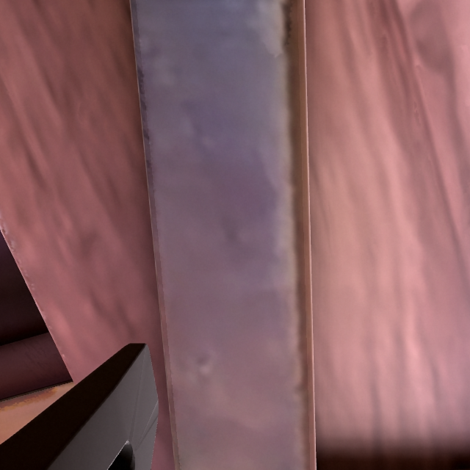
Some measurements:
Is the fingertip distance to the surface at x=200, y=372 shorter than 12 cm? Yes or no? Yes
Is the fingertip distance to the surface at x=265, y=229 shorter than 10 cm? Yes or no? Yes
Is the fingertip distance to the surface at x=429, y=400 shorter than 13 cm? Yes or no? Yes
